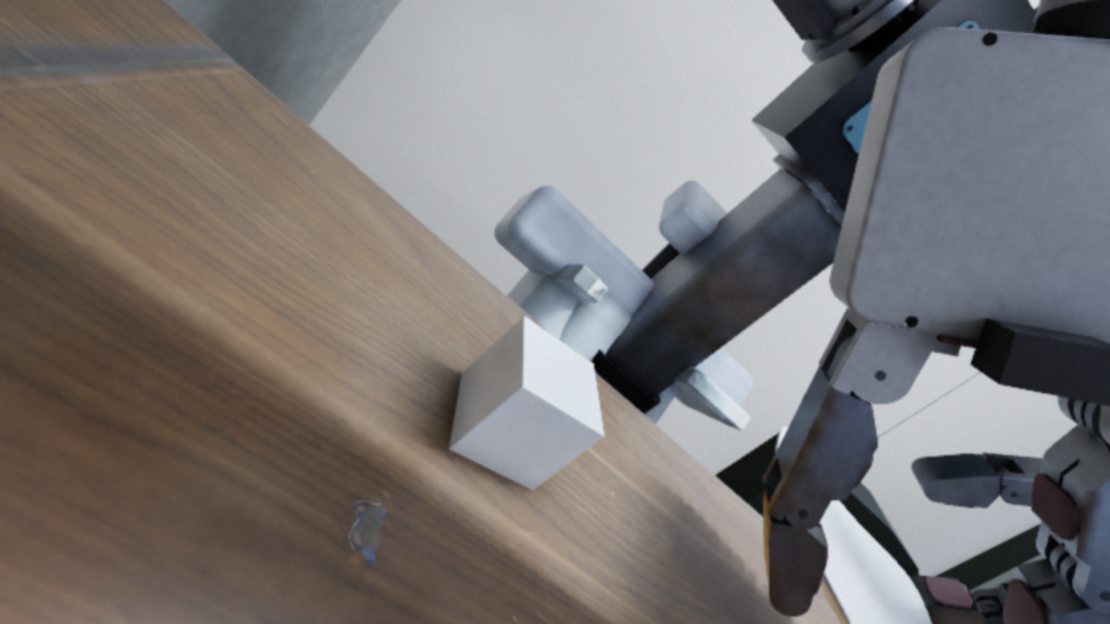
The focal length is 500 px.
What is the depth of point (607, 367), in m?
0.778
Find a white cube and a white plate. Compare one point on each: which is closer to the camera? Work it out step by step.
White cube: at (521, 416), depth ≈ 28.8 cm
White plate: at (875, 609), depth ≈ 38.1 cm
Depths: 28.8 < 38.1
Answer: white cube
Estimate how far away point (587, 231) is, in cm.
76.8
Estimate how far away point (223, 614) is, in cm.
17.2
